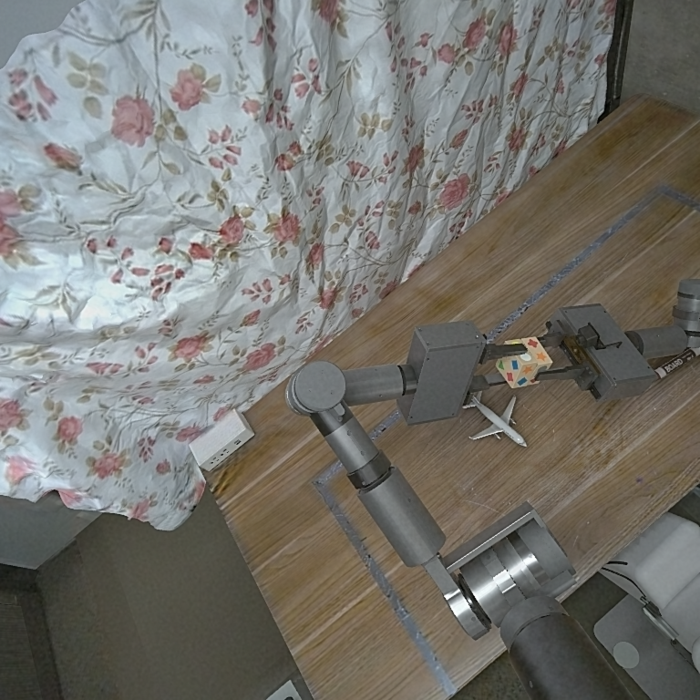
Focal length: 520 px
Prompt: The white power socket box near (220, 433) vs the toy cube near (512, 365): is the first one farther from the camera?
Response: Yes

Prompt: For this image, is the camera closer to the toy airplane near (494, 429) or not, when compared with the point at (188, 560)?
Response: Yes

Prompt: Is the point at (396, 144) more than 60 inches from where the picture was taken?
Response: No

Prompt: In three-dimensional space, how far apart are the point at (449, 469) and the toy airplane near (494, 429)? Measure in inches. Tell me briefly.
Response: Close to 4.8 inches.

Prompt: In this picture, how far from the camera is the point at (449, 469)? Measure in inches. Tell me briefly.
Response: About 41.7 inches.

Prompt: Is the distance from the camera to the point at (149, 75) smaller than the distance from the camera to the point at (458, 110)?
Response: Yes

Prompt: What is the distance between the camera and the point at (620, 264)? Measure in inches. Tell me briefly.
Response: It's 45.4 inches away.

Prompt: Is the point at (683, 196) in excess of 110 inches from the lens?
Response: No

